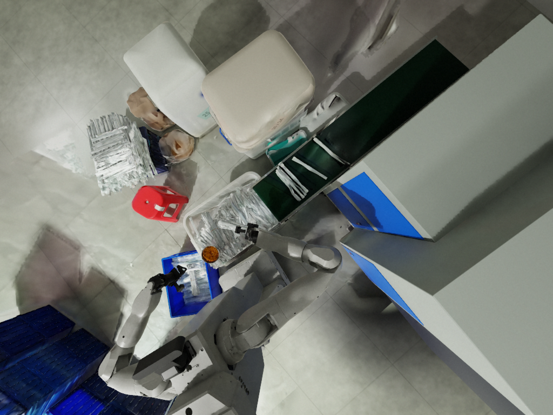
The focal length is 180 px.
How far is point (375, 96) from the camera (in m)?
1.347
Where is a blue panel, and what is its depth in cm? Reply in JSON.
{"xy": [357, 223], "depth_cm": 143.2}
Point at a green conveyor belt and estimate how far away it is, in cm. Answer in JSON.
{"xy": [382, 106], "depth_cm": 133.5}
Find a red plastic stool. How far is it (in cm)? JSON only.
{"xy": [155, 199], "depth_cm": 158.8}
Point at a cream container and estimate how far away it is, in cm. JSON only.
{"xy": [260, 81], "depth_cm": 120.8}
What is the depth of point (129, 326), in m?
0.944
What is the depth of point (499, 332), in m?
0.504
